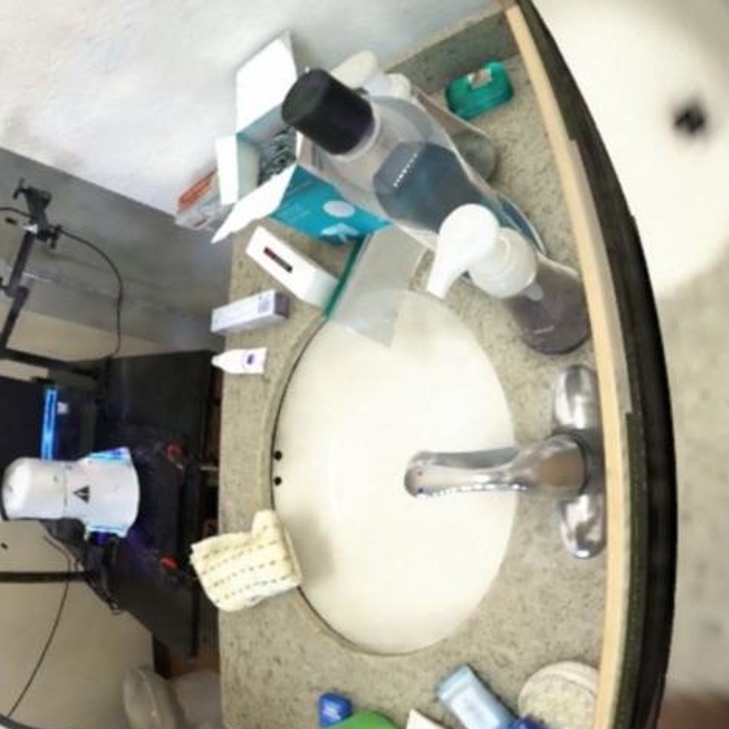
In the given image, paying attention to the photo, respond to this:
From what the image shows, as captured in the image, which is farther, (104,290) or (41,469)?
(104,290)

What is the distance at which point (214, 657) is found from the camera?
189.3 cm

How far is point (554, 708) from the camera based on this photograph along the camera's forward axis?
0.32 metres

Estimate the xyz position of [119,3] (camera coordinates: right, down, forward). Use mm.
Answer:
(-264, -388, 358)

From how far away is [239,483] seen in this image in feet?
2.08

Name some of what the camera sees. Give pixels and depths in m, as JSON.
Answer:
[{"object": "cream dashed cloth", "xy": [270, 562], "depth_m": 0.518}, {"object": "clear plastic bag", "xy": [359, 299], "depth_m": 0.541}]

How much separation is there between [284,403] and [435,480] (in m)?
0.37

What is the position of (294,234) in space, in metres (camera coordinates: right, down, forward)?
(-0.098, -0.183, 0.646)

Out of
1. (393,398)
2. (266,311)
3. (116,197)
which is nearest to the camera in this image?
(266,311)

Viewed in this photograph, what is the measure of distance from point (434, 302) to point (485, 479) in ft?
0.98

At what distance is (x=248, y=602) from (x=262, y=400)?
0.910ft

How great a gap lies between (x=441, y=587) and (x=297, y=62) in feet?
2.19

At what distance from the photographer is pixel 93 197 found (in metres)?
0.99

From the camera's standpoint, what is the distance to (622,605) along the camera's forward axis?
8.06 inches

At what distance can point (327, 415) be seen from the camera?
2.212 ft

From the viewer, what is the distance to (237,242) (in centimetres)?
73.7

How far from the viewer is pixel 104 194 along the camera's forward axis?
985mm
